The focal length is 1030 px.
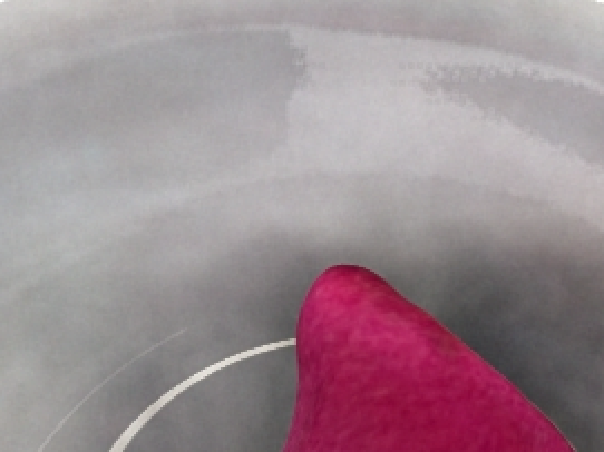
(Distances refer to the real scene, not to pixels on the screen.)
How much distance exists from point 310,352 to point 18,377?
0.184 ft

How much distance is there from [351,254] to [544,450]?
0.152 ft

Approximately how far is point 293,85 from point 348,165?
2.3 centimetres

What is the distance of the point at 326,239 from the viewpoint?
0.539 feet

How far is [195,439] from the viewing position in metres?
0.17

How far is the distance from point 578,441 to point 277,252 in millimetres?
60

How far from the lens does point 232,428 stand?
17.4cm

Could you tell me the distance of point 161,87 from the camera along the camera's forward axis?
129mm

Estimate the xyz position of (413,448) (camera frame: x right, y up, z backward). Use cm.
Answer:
(1.4, -2.8, -12.6)

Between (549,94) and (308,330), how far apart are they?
0.04 m

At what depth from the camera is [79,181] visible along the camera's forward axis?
0.482 ft

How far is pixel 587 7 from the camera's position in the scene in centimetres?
10.6

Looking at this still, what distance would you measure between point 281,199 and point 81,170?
30 millimetres

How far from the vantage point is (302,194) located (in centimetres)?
15.8

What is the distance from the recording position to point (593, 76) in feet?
0.37

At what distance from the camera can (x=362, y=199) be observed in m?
0.16

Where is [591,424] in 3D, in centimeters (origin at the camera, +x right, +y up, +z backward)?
(4.9, -3.3, -16.7)

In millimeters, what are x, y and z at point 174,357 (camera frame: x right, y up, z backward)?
(-21, -22, -174)
